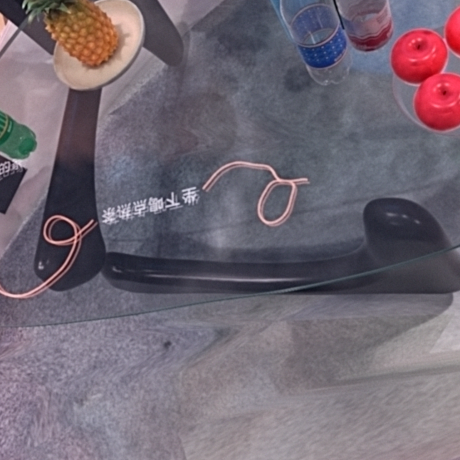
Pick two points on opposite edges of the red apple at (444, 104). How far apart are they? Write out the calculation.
Real span ~ 7.0 cm
Edges: (444, 73), (444, 131)
Span in pixels = 131 - 73 = 58 px
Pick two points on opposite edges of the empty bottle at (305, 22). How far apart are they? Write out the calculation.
Real span ~ 6.2 cm
Edges: (289, 30), (335, 10)
Span in pixels = sqrt((335 - 289)**2 + (30 - 10)**2) = 50 px
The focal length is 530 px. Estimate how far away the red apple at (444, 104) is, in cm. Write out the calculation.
Distance = focal length * real span / span in pixels = 530 * 7.0 / 58 = 64.0 cm
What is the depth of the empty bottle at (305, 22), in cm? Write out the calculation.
Distance = focal length * real span / span in pixels = 530 * 6.2 / 50 = 65.7 cm
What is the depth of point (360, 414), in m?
0.956
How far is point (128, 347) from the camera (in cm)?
117.7
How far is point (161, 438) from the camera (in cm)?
107.6
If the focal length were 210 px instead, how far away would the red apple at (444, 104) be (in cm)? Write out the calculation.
Distance = focal length * real span / span in pixels = 210 * 7.0 / 58 = 25.3 cm
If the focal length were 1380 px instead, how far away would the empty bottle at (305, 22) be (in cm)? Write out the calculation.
Distance = focal length * real span / span in pixels = 1380 * 6.2 / 50 = 171.1 cm
